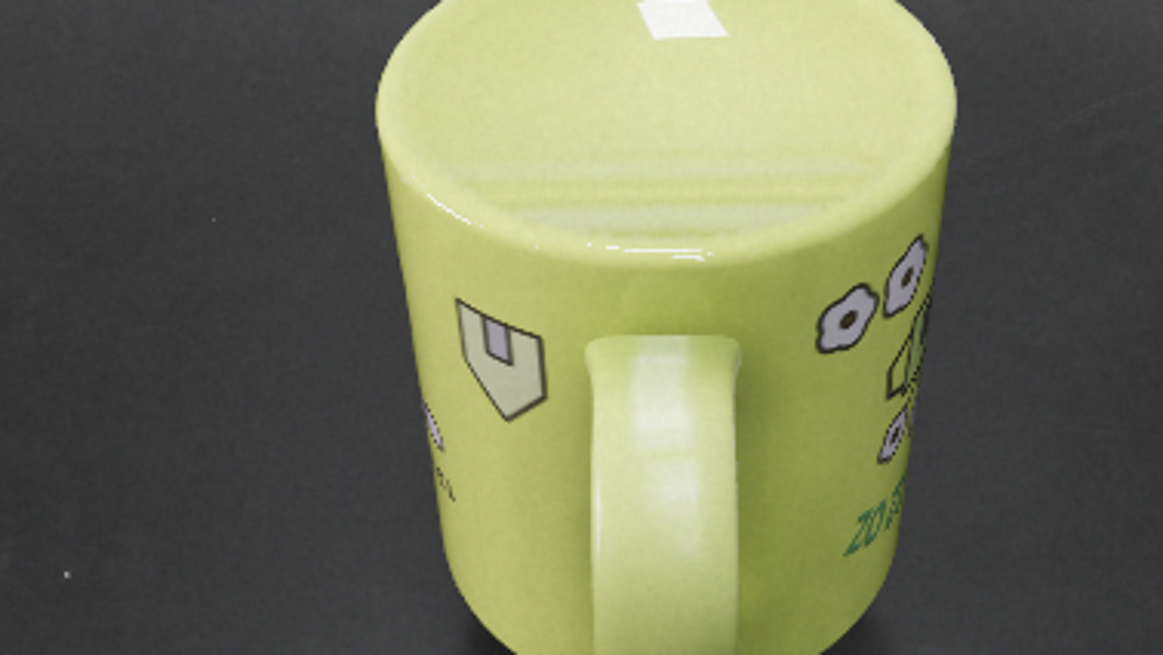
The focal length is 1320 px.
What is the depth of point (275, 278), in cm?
36.5
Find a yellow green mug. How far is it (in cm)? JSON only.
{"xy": [727, 106], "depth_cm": 18.9}
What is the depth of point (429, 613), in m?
0.272
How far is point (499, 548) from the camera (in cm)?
20.6
